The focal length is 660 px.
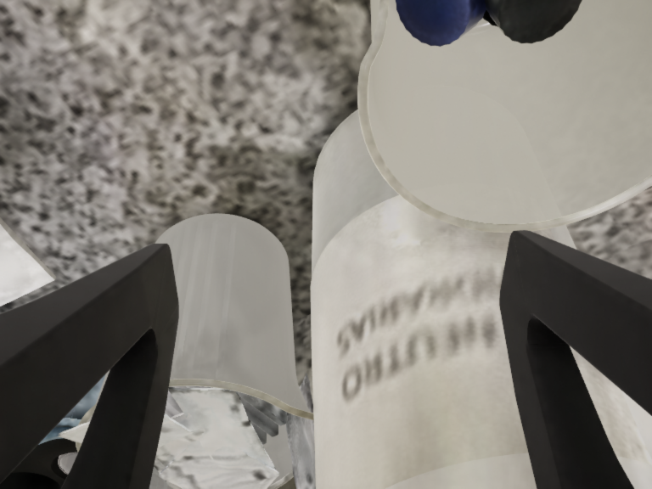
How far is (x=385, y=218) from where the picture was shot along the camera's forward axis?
18.6 cm

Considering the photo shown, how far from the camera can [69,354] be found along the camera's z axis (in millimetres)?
67

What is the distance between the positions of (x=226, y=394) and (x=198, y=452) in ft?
0.11

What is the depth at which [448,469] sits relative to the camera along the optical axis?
12.7 cm

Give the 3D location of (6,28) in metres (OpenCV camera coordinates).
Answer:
(-0.105, -0.071, 0.219)

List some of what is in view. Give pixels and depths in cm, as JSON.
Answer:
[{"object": "packet", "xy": [216, 408], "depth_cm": 21.5}]

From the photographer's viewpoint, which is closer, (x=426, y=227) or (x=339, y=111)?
(x=426, y=227)

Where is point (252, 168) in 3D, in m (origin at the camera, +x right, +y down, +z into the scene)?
(-0.029, -0.030, 0.260)

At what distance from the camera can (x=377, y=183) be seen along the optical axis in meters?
0.20

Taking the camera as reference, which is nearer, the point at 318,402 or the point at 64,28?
the point at 318,402

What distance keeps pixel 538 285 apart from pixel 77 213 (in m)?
0.23

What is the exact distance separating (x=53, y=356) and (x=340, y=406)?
103mm

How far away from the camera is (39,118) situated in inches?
9.51

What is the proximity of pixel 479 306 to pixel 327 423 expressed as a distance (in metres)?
0.05

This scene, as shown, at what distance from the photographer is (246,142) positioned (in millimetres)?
252

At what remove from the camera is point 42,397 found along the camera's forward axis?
0.06 meters

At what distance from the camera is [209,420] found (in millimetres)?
218

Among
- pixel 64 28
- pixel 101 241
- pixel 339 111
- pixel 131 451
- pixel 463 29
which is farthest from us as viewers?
pixel 101 241
